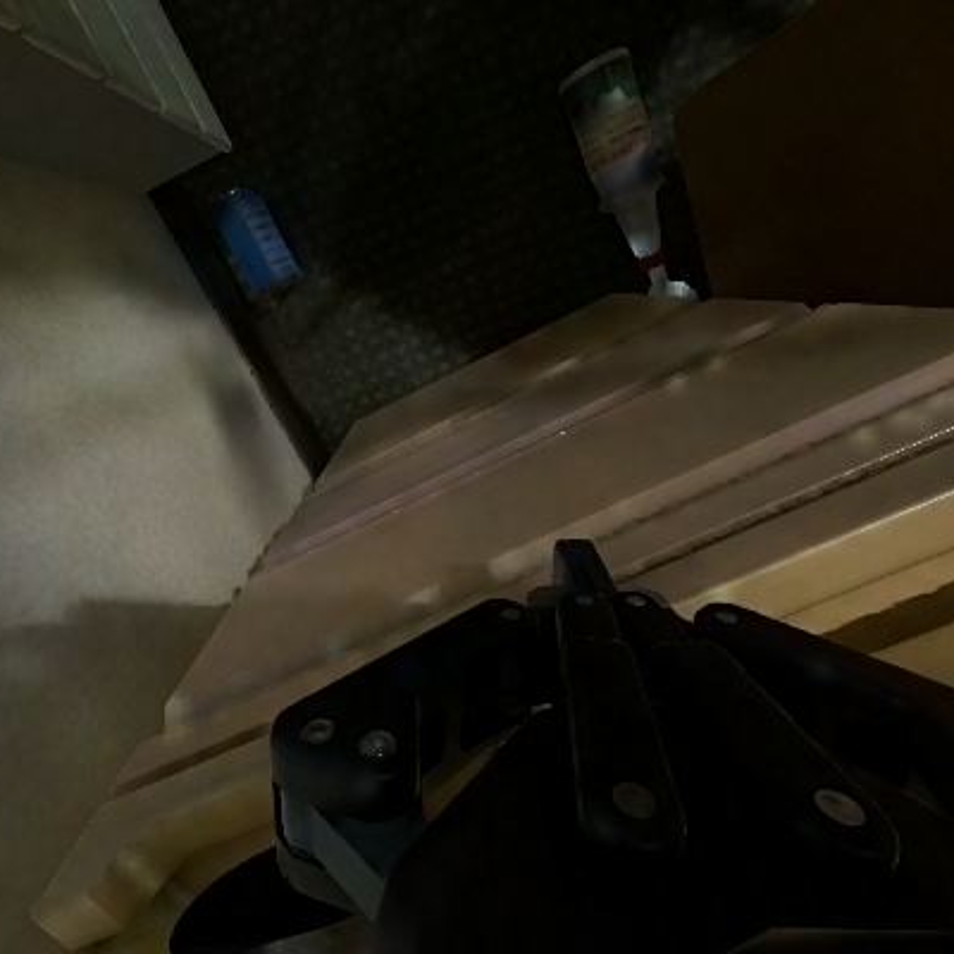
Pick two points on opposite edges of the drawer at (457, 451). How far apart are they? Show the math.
True size: about 38.6 cm
Edges: (276, 537), (778, 300)
Size in the image = sqrt((778 - 276)^2 + (537 - 300)^2) = 555 px
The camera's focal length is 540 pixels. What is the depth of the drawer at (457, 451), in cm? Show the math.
Distance from the camera = focal length * true size / size in the image = 540 * 38.6 / 555 = 37.6 cm
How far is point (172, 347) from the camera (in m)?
0.55
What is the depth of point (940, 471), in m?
0.15
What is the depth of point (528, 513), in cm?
24.5
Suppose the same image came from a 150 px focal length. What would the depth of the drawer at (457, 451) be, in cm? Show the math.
Distance from the camera = focal length * true size / size in the image = 150 * 38.6 / 555 = 10.4 cm
